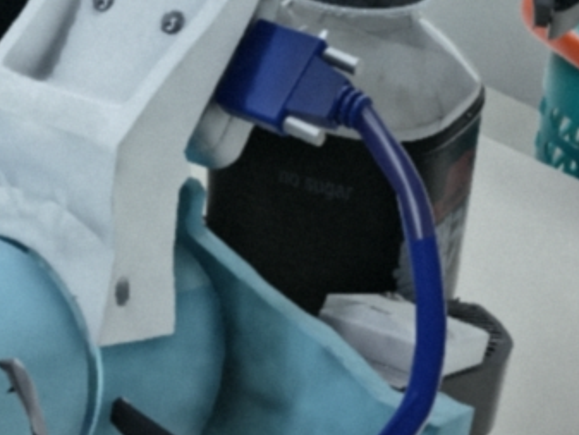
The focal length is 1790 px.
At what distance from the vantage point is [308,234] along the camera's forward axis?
0.47m

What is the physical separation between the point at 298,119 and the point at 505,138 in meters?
0.77

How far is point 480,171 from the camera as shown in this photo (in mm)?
821

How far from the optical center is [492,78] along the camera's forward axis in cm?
119.1

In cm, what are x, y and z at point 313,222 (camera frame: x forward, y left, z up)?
(47.0, -0.6, -0.1)

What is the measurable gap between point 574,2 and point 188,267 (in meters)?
0.13

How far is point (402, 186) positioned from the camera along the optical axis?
1.210 feet

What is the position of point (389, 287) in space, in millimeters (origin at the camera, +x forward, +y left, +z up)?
(476, -26, -19)

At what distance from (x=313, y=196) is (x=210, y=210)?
3.7 cm

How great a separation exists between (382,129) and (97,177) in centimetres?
6.1

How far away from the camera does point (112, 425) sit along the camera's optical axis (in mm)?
380

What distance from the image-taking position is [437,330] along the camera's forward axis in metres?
0.36

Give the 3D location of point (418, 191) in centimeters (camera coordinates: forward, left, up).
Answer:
(36.8, -2.6, 0.5)

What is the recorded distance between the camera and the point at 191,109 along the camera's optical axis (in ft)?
1.25

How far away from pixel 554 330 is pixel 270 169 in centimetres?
29.1

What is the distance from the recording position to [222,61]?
386 millimetres

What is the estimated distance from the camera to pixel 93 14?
0.40 metres
